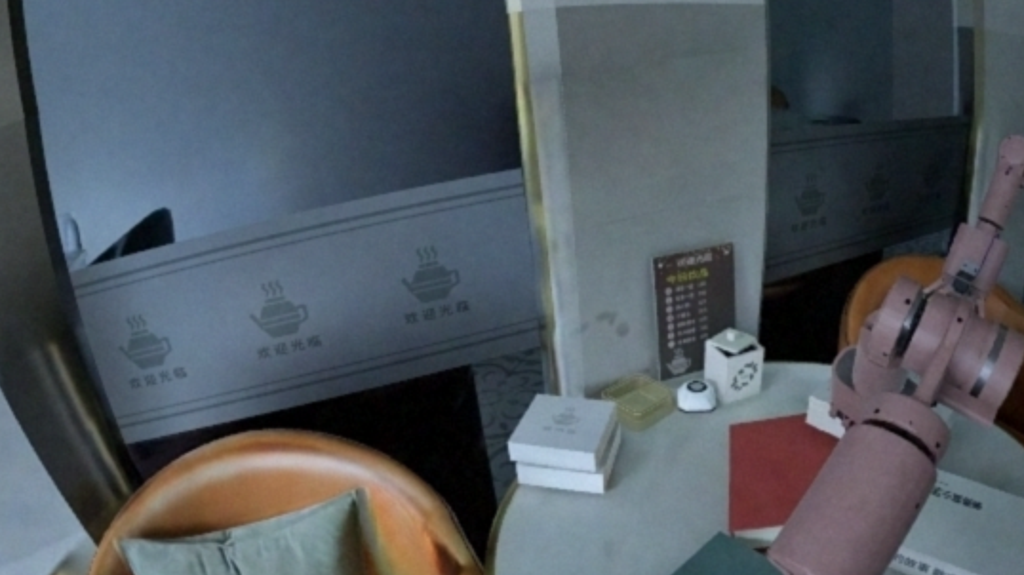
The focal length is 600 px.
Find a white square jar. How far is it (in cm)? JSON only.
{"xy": [731, 374], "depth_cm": 87.7}
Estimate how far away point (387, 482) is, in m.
0.80
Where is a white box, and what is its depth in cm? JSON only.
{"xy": [558, 436], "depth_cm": 77.0}
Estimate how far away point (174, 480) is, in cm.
75.7
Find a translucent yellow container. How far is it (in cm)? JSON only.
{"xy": [640, 406], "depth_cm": 90.8}
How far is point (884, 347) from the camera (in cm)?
33.9
